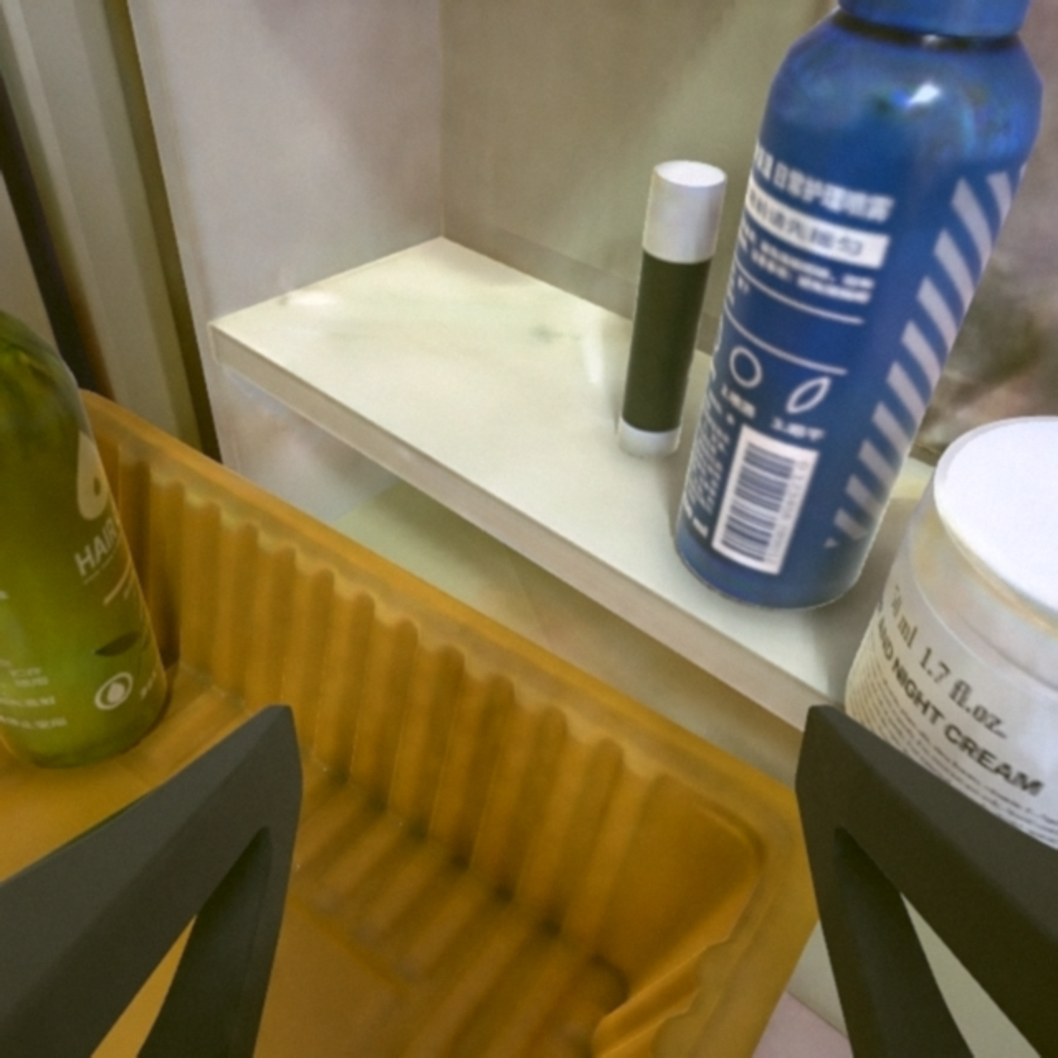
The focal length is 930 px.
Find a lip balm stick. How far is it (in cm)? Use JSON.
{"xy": [663, 326], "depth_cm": 20.8}
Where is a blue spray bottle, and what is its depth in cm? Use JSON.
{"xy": [872, 172], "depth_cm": 13.4}
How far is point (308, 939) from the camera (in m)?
0.23
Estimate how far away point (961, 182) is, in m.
0.13
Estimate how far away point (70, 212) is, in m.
0.41
